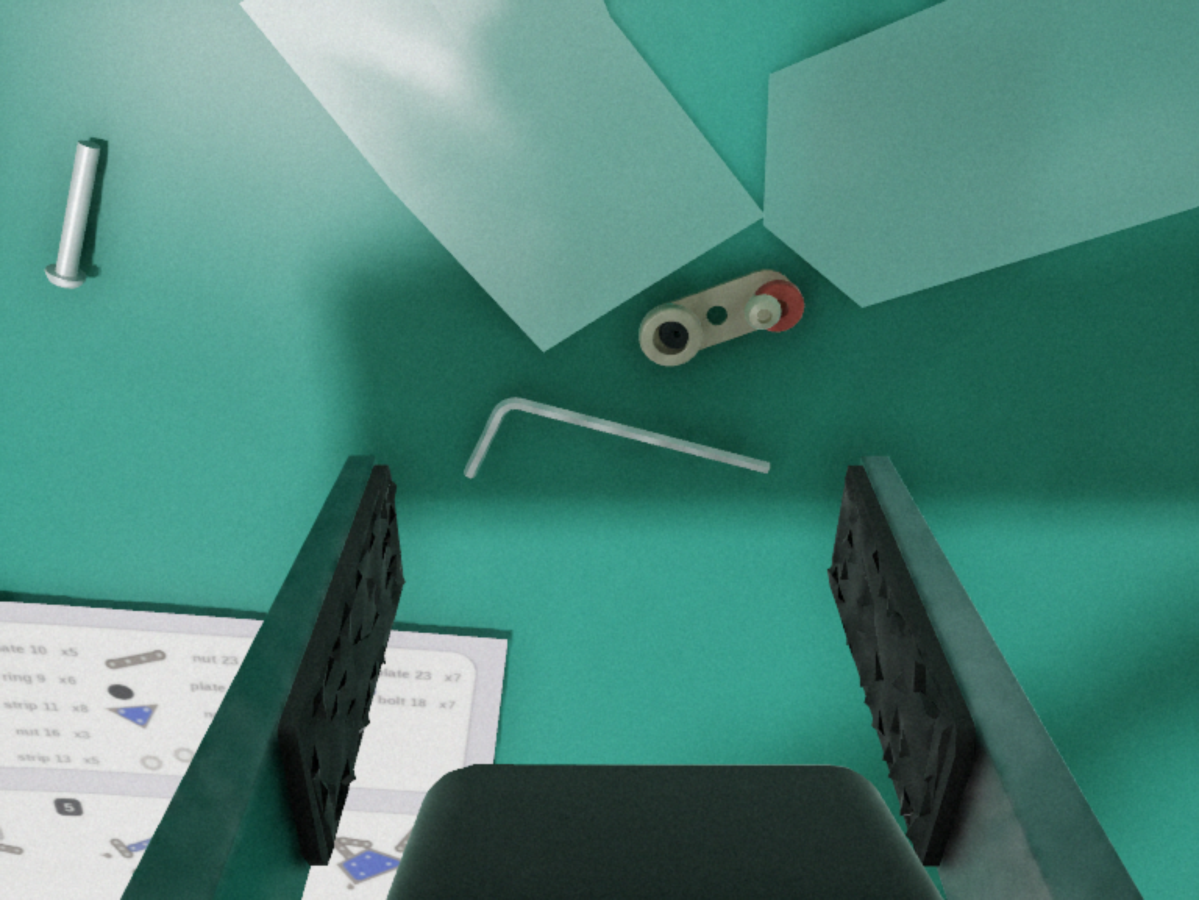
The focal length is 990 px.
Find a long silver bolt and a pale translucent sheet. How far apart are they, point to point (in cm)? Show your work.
Long silver bolt: pixel (81, 194), depth ≈ 14.1 cm
Pale translucent sheet: pixel (640, 191), depth ≈ 14.3 cm
Difference across the image ≈ 8.0 cm
Depth difference = 14.3 − 14.1 = 0.2 cm
Straight-line distance = √(difference across the image² + depth difference²) = √(8.0² + 0.2²) = 8.0 cm
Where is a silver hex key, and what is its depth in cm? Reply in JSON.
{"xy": [523, 403], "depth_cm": 16.1}
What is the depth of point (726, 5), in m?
0.132
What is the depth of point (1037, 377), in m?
0.161
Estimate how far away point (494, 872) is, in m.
0.040
